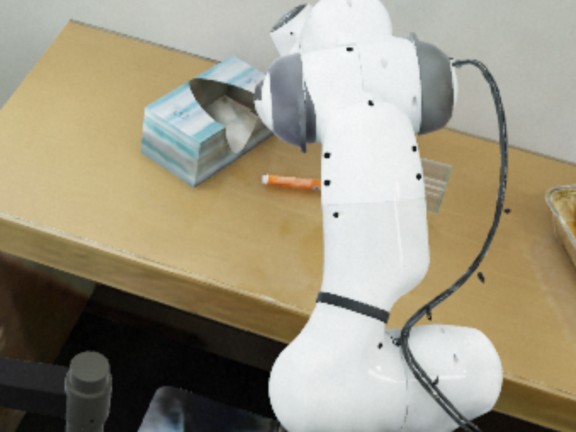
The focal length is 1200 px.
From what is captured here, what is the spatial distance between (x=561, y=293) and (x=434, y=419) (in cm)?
68.3

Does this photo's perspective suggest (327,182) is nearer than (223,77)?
Yes

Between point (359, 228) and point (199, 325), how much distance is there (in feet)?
4.900

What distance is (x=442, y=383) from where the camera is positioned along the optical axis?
126.3cm

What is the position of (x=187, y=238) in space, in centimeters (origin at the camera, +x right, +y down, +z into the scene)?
(-15.5, 3.6, 184.7)

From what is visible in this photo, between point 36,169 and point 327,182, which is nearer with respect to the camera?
point 327,182

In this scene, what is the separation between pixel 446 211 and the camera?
199.6cm

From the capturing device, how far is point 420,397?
1.256 meters

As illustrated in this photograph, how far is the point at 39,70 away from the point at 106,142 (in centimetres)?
22.3

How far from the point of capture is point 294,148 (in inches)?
80.79

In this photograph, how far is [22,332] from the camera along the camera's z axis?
218.0 centimetres

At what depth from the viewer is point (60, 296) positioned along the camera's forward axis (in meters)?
2.373

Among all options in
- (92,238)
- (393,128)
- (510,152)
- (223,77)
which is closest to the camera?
(393,128)

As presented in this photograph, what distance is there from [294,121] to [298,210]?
62.3 centimetres

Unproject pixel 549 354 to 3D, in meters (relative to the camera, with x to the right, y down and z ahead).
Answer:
(0.383, 0.203, 1.796)

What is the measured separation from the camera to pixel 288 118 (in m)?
1.325

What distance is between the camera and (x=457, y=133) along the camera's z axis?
84.99 inches

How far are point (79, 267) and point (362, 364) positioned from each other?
0.733 m

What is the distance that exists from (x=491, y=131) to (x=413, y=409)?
101.1 centimetres

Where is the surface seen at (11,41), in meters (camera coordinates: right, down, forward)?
(-0.545, -0.344, 2.324)

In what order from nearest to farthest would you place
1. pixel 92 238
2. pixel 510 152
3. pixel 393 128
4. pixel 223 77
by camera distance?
pixel 393 128, pixel 92 238, pixel 223 77, pixel 510 152

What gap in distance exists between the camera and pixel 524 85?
6.891ft

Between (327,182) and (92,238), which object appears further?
(92,238)
